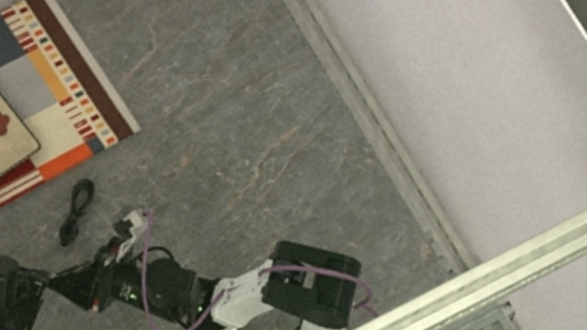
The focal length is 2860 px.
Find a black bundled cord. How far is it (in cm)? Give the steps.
Location: (72, 231)
Edge pixels: (66, 245), (87, 179)
Apparent size = sqrt((87 - 66)**2 + (245 - 179)**2) = 69 px
True size ~ 11.1 cm
Distance from the camera = focal length * true size / apparent size = 2860 * 11.1 / 69 = 460.1 cm
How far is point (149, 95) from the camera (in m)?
4.497
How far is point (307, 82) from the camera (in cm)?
452.7
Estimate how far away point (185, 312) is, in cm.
417.8
